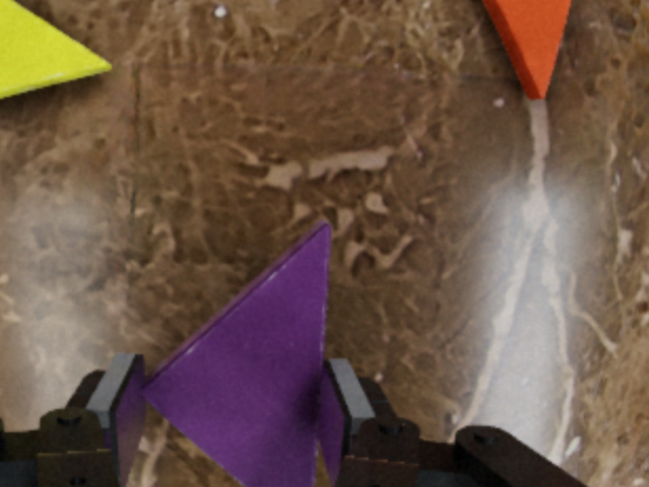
Operator: distance the spot at <348, 66> and the spot at <561, 157>
Report lengths in millimetres. Just the number.
Robot: 77
Operator: How far from the camera would you say the spot at <561, 157> is (millimetres)? Just the number.
Robot: 189
Operator: How distant is the spot at <234, 380> from the spot at <62, 20> (millimetres)? Just the number.
Robot: 117
Operator: depth of the spot at <234, 380>
Report lengths in millimetres. Just the number.
Robot: 149
Operator: I'd like the distance from the camera to the spot at <62, 20>. Report lengths in millimetres. Just the number.
Robot: 159
Operator: Give me the depth of the spot at <586, 64>. Report lengths in millimetres. Just the number.
Robot: 184
Operator: Please give distance of the spot at <89, 237> from the spot at <504, 348>. Report lengths in millimetres. Just the number.
Robot: 141
